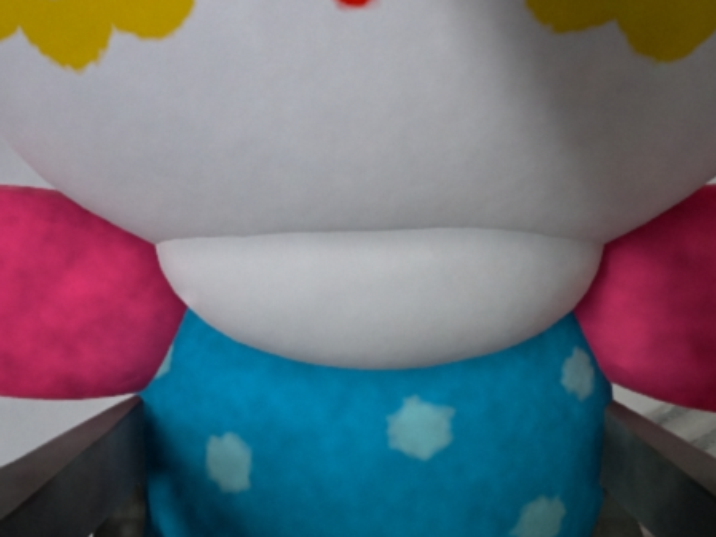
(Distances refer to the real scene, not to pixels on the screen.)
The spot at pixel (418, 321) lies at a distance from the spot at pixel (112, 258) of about 40 mm.
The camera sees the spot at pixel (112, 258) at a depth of 96 mm.
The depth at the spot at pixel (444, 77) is 67 mm.
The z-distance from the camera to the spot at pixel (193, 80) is 70 mm.
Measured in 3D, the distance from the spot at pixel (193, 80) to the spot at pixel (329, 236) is 21 mm.
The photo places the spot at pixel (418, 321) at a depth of 82 mm.
